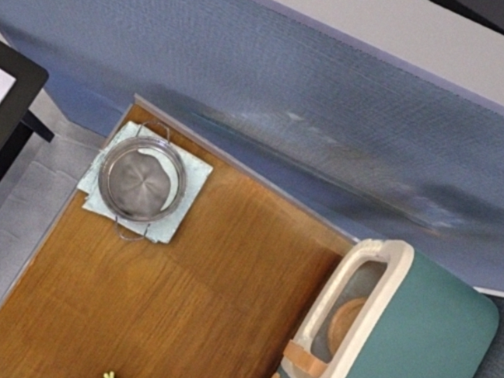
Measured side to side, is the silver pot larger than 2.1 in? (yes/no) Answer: yes
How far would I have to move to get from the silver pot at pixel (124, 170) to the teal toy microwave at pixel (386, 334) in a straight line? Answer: 12.7 in
